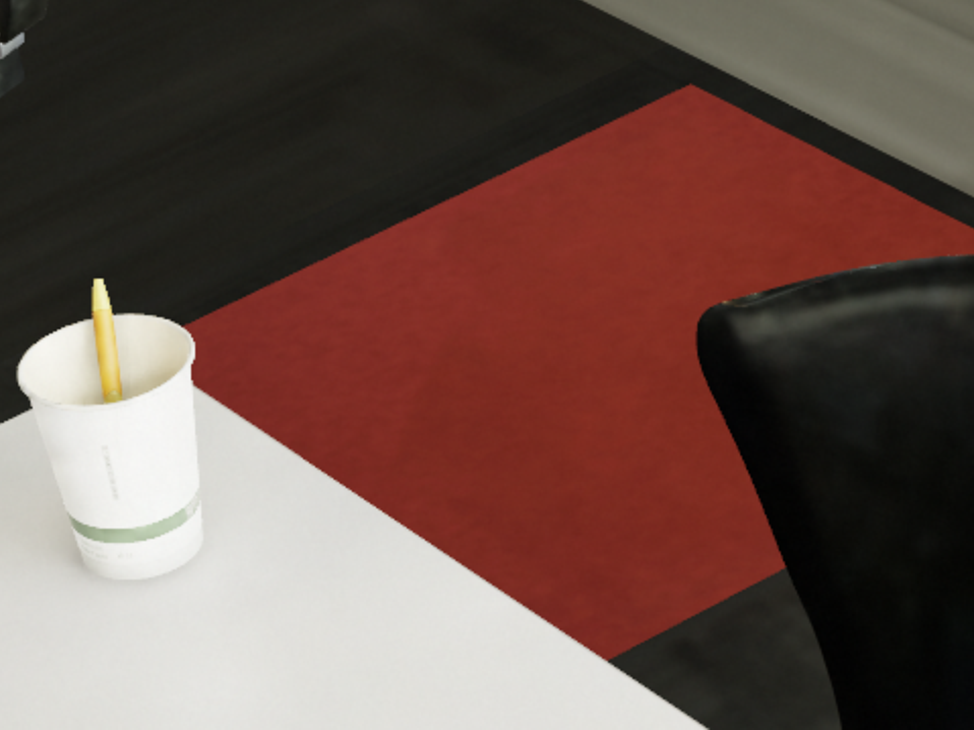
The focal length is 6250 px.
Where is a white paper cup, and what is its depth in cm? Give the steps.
Pixel: (112, 456)
Edges: (46, 450), (195, 444)
Size in the image = sqrt((195 - 46)^2 + (450 - 444)^2) = 149 px
True size ≈ 7.3 cm
Distance = focal length * true size / size in the image = 6250 * 7.3 / 149 = 306.2 cm
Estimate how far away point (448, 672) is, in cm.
297.3
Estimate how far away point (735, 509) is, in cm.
441.1
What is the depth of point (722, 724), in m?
4.180
